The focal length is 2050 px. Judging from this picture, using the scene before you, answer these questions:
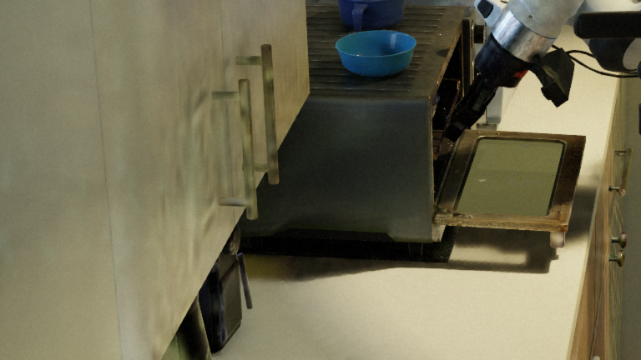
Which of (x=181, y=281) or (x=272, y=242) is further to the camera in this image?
(x=272, y=242)

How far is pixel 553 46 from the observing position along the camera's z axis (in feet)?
10.197

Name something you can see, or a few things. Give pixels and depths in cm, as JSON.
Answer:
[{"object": "blue bowl", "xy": [366, 55], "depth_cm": 301.1}]

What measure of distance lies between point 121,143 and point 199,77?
0.251m

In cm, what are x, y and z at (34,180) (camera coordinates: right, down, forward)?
(-20.1, 0.0, 143.9)

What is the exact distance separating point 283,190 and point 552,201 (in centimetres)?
39.2

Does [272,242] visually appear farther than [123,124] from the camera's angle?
Yes

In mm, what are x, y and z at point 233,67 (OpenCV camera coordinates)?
(-85, -111, 2006)

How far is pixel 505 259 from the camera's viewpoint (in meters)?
2.961

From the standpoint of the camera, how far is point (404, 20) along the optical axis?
3.179 metres

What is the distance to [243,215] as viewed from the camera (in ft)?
9.810

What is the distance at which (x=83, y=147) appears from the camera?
60.91 inches

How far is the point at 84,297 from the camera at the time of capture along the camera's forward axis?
1.563 metres

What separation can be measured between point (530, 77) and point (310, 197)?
819mm

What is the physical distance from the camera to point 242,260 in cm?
275.5

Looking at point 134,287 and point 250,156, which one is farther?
point 250,156

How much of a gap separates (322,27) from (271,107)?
1151 millimetres

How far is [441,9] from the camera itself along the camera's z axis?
3.221 metres
